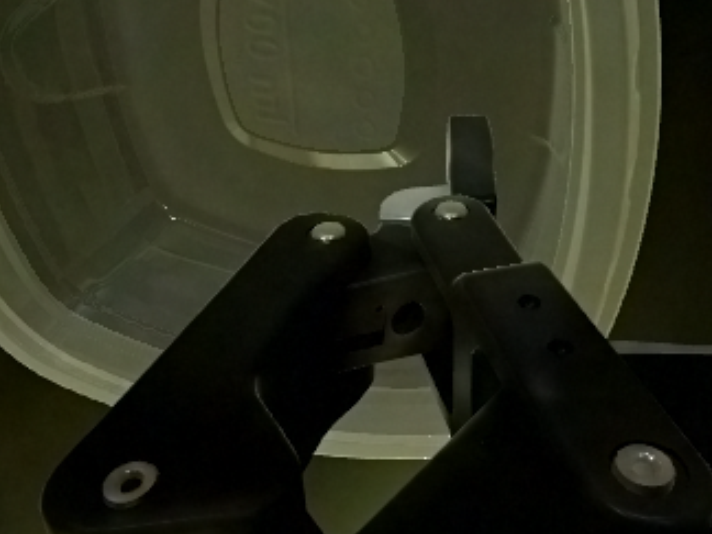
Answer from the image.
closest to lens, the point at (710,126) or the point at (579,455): the point at (579,455)
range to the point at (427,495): 8.4 cm
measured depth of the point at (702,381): 9.3 cm
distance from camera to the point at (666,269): 21.9 cm
